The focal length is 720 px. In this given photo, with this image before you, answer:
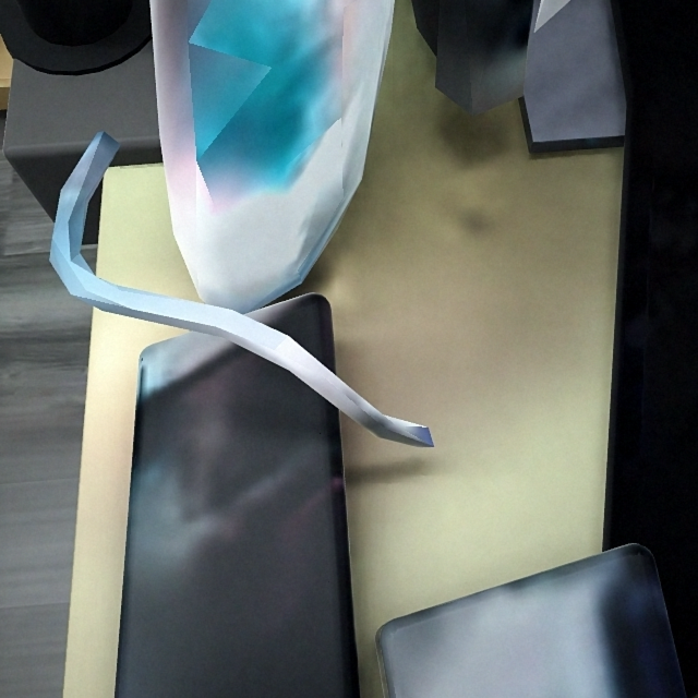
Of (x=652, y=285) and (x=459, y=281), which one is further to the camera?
(x=459, y=281)

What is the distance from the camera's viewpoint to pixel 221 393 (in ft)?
0.494

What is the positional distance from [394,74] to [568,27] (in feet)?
0.174

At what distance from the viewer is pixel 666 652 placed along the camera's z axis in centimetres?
10.9

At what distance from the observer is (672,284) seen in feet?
0.537

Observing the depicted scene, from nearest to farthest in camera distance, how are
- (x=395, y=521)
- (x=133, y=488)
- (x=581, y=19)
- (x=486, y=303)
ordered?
(x=133, y=488), (x=395, y=521), (x=486, y=303), (x=581, y=19)

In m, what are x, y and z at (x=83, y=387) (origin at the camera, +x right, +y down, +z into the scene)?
(-0.425, 0.062, 1.148)

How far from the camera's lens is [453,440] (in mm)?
171

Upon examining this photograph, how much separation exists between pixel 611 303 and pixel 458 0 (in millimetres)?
83

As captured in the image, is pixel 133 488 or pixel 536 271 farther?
pixel 536 271

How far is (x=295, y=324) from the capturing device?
6.16 inches

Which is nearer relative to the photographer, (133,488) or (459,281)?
(133,488)

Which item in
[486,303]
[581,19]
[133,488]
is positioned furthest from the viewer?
[581,19]

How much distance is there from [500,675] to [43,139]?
17.6 cm

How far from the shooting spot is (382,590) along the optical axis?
15.8cm

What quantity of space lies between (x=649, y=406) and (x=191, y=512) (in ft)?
0.321

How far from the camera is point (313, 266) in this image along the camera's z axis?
19.0cm

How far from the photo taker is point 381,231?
0.636 ft

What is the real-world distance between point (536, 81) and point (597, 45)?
0.91 inches

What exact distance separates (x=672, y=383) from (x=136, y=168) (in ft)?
0.496

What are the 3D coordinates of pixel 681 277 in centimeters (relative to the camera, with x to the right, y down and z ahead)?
(7.6, -1.6, 16.4)

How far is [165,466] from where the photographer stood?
0.475 ft

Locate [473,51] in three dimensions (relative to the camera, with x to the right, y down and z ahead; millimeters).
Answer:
(30, -71, 170)
